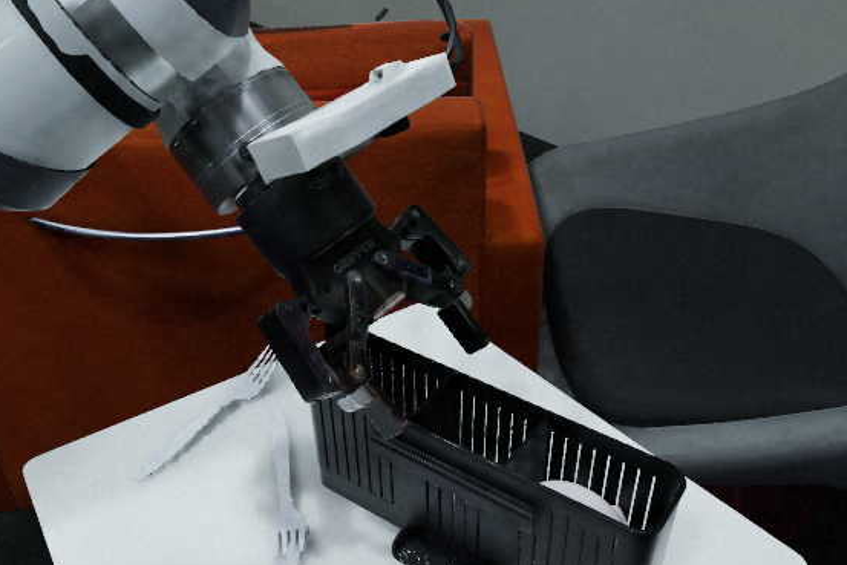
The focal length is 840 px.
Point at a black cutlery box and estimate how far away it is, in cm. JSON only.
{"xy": [415, 457], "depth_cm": 53.4}
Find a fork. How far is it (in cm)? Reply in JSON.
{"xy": [288, 512], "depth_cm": 61.3}
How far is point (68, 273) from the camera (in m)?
1.003
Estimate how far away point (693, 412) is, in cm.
99.0
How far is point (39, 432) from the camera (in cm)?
115.5
